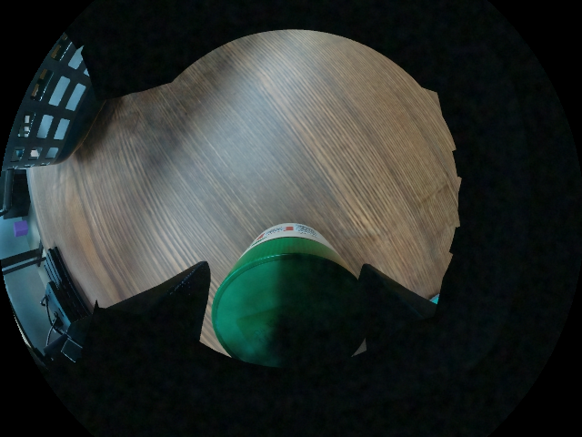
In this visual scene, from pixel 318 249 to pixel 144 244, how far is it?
0.167 meters

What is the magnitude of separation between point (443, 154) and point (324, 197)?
125mm

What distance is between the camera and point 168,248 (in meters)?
0.154

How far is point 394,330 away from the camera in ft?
0.205

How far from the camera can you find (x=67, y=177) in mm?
144

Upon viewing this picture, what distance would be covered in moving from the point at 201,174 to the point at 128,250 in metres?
0.113

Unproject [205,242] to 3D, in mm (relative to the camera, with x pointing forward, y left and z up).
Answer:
(154, 70, -20)

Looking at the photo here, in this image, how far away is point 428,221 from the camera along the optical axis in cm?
15.2

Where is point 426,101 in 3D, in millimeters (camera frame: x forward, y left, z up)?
(139, -128, 110)

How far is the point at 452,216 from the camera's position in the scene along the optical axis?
5.97 inches

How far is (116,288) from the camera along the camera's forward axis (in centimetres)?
16.0

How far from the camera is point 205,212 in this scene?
0.495 ft

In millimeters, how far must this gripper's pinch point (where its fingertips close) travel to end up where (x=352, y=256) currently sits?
72

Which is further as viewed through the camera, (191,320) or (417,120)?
(417,120)

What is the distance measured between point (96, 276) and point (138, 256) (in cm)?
9.6

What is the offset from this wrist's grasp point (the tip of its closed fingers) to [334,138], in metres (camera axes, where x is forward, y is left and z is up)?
(0.039, -0.036, 0.091)

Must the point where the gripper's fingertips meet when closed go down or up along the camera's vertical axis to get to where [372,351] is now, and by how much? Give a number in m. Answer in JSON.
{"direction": "up", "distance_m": 0.019}

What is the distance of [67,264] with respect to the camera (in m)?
0.158

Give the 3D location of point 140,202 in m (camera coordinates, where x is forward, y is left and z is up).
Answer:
(0.149, 0.138, 0.015)

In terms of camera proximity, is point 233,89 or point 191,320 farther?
point 233,89

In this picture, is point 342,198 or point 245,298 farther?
point 342,198

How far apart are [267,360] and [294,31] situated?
0.803 feet

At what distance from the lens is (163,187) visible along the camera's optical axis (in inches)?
5.83

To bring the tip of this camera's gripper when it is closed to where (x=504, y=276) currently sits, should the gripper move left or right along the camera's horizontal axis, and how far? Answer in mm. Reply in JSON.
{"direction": "right", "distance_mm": 24}

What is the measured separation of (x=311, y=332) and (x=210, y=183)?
12.7cm
